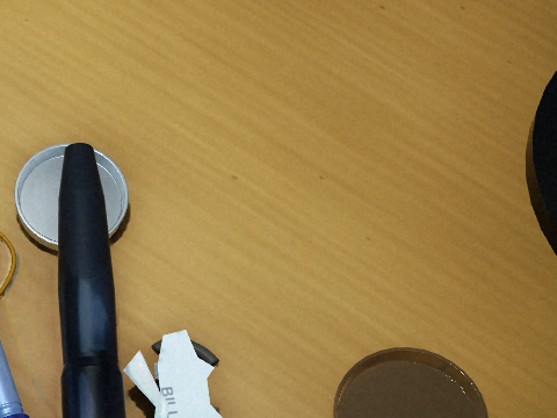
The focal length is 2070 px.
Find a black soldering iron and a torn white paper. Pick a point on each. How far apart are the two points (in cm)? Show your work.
Black soldering iron: pixel (88, 226), depth ≈ 69.5 cm
Torn white paper: pixel (179, 372), depth ≈ 66.3 cm
Offset across the image ≈ 5.5 cm
Depth offset = 69.5 - 66.3 = 3.2 cm
Distance = √(offset across the image² + depth offset²) = √(5.5² + 3.2²) = 6.4 cm
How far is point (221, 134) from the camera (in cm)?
74.7
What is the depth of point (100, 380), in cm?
66.7
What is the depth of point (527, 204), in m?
0.741
